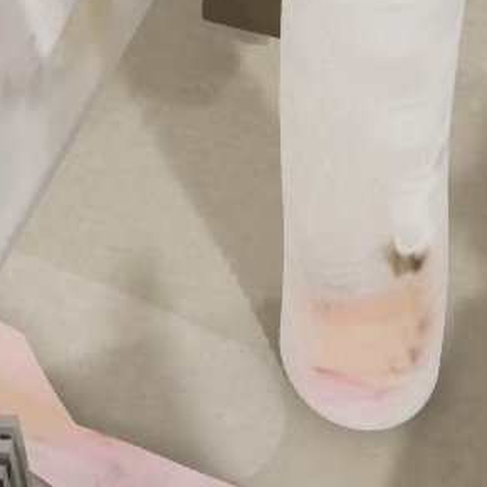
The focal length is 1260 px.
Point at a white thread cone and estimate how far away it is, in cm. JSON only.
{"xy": [366, 212], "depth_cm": 30.8}
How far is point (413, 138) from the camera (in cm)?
28.9
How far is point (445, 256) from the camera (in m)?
0.352
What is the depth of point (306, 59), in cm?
27.6
